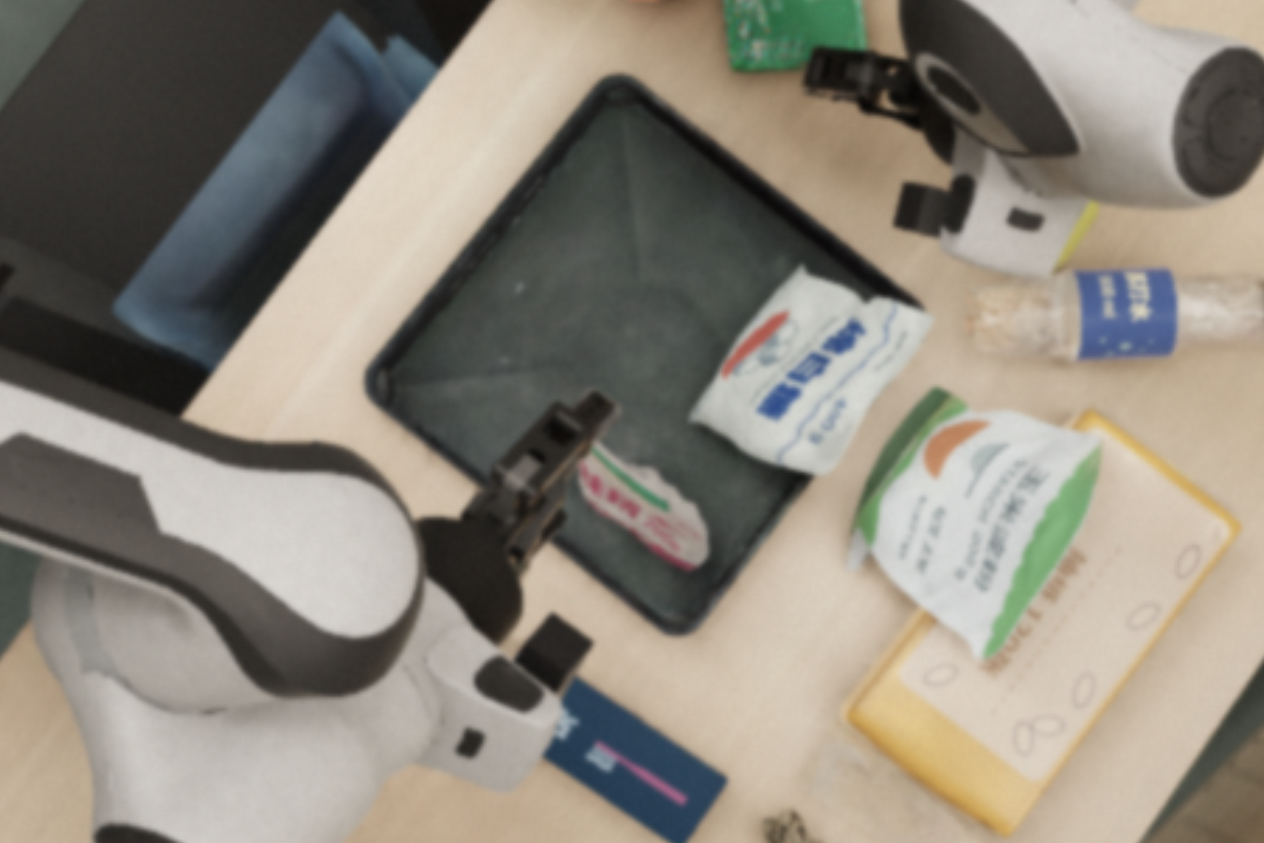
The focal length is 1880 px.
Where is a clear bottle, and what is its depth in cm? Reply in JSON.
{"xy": [1164, 321], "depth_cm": 123.7}
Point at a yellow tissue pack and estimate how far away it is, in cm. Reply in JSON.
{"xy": [1124, 605], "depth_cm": 120.4}
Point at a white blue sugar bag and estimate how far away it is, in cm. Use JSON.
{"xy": [796, 358], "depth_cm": 118.1}
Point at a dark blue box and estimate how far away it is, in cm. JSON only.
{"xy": [672, 807], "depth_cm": 122.4}
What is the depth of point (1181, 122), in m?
0.839
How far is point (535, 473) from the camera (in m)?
0.910
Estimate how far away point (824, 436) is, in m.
1.131
